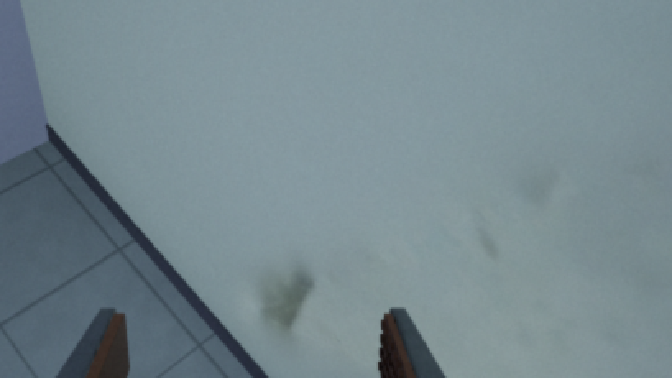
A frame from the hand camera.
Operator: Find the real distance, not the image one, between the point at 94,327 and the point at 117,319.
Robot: 8 mm
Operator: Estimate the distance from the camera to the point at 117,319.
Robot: 171 mm
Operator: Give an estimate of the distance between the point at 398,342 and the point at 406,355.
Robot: 6 mm
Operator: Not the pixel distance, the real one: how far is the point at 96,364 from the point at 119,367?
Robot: 18 mm
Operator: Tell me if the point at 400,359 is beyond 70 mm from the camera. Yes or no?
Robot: Yes
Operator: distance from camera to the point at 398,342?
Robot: 170 mm
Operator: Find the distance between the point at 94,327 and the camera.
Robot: 165 mm
